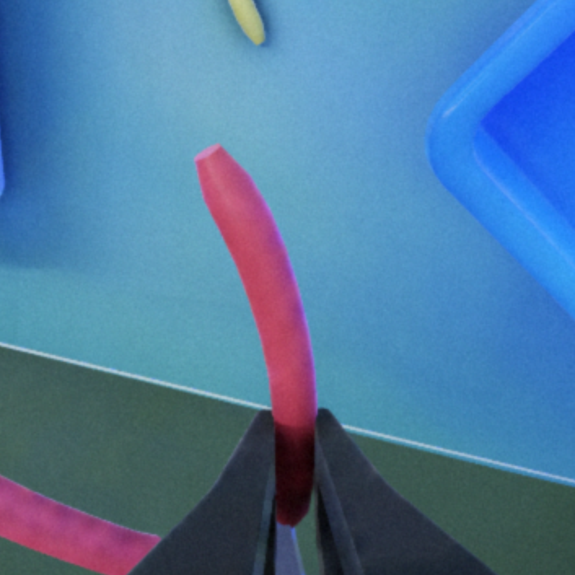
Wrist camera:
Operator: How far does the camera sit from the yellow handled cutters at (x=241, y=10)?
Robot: Around 215 mm.
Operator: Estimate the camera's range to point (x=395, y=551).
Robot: Around 60 mm.
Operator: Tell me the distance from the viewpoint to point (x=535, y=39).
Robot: Around 154 mm.
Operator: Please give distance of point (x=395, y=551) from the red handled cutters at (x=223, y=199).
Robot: Around 50 mm.
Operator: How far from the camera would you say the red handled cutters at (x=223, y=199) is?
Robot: Around 79 mm.
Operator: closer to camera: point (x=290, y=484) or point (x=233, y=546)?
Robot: Point (x=233, y=546).
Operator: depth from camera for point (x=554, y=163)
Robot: Around 248 mm.
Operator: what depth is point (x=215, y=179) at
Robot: Around 79 mm.
